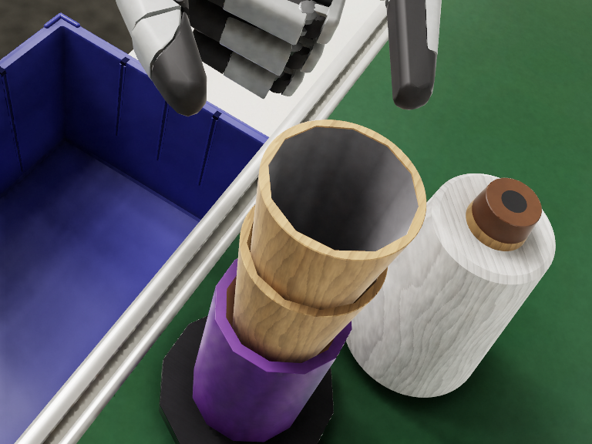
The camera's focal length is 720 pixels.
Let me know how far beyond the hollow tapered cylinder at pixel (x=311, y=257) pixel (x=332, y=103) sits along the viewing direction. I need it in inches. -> Approx. 10.9 in
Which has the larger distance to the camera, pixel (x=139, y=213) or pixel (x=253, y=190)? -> Pixel (x=139, y=213)
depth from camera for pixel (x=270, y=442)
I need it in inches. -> Approx. 13.2 in
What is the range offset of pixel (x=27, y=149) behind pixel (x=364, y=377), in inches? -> Approx. 8.7 in
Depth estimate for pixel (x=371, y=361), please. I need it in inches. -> Approx. 14.1 in
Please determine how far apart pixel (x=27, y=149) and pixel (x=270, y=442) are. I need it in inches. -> Approx. 14.7 in
